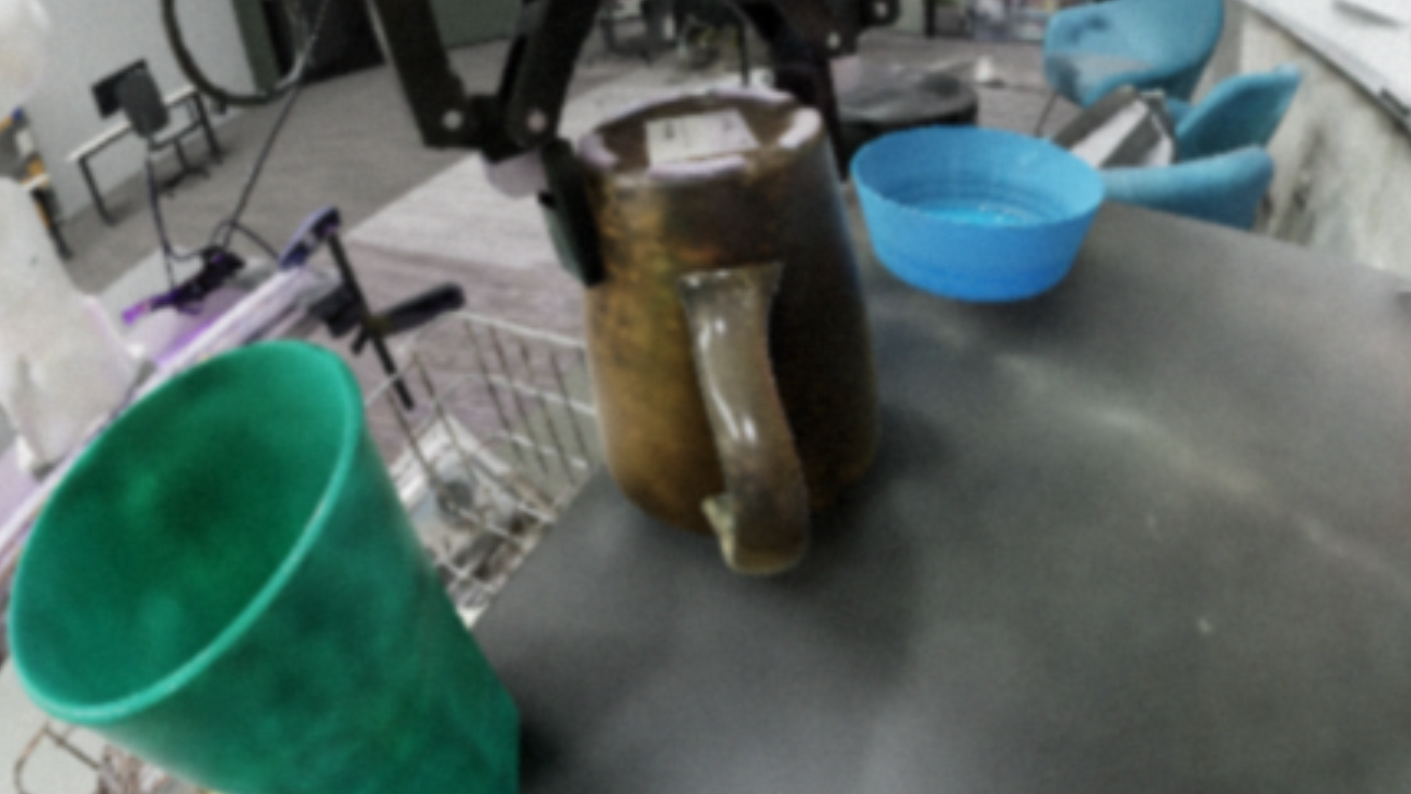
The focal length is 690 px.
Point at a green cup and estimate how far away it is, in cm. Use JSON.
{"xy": [244, 618], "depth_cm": 6.5}
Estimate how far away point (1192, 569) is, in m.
0.184
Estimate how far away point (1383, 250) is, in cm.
90.4
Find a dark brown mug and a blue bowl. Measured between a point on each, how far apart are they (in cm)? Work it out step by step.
Dark brown mug: pixel (726, 247), depth ≈ 15.2 cm
Blue bowl: pixel (936, 205), depth ≈ 36.7 cm
Gap across the image ≈ 11.7 cm
Depth gap = 36.7 - 15.2 = 21.5 cm
Straight-line distance = sqrt(gap across the image^2 + depth gap^2) = sqrt(11.7^2 + 21.5^2) = 24.5 cm
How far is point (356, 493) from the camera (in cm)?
9.0
